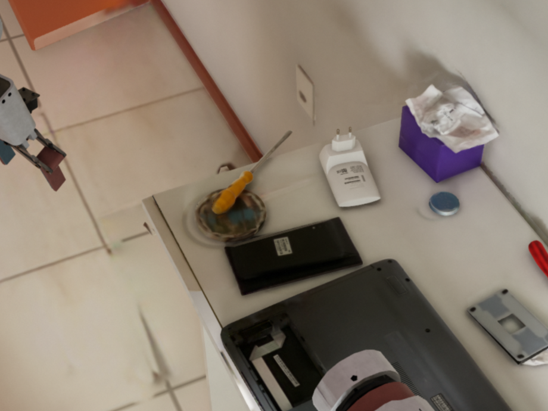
What depth would a depth sensor at the camera report for pixel [127, 5]?
Answer:
10.1 feet.
I want to know how far pixel [295, 233] is from the camera.
Answer:
4.7 feet.
The yellow screwdriver near [223, 204] is how far from the camera?
Answer:
4.7 feet.
what is distance of the blue disc near [442, 206] to the camera
Answer:
4.8 feet.
Judging from the image, how far is the grey bracket plate near [494, 310] from the black laptop battery near [317, 251]?
Answer:
0.8 feet.
For the log: distance between the white plug charger near [350, 167] and the yellow screwdriver near [223, 204]?
Answer:
0.7 feet.
Quick one: depth of the crumpled white wrapping near [464, 115]?
Answer:
4.8 feet.
how about the black laptop battery near [317, 251], is it farther than 3 feet from the camera
Yes or no?
Answer:
Yes.
